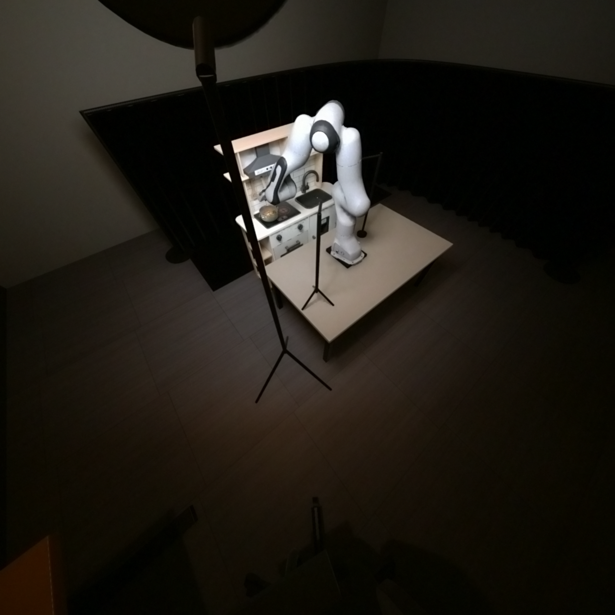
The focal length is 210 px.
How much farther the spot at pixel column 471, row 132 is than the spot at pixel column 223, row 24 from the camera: 1.60 m.
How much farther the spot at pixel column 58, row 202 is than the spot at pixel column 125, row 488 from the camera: 0.61 m.
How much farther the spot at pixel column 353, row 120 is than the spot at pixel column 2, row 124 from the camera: 0.87 m.
